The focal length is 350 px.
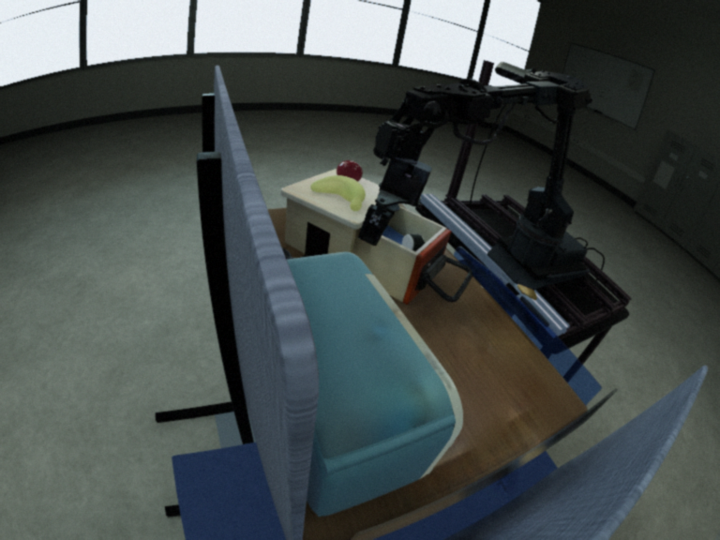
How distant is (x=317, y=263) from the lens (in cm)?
31.8

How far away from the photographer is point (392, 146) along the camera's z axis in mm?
353

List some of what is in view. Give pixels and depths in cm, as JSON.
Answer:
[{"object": "banana", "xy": [342, 185], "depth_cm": 52.2}]

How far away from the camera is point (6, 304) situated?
3.449 ft

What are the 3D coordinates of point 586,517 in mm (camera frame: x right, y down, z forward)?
(165, 181, 175)

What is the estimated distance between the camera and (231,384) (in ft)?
1.433

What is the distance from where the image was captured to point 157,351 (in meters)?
1.110

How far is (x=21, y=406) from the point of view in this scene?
0.756 metres

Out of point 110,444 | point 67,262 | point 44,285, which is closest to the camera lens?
point 110,444

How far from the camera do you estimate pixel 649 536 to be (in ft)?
2.265

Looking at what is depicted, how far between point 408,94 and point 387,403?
1.026 ft

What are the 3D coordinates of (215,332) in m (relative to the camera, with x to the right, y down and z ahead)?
(-0.543, 0.234, 1.237)

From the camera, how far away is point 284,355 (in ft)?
0.242

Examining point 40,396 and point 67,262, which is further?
point 67,262

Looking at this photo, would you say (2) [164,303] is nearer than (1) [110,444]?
No

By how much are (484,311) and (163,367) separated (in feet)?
3.472

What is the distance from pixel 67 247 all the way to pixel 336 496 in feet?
6.597

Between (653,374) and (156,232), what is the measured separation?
2.763 m
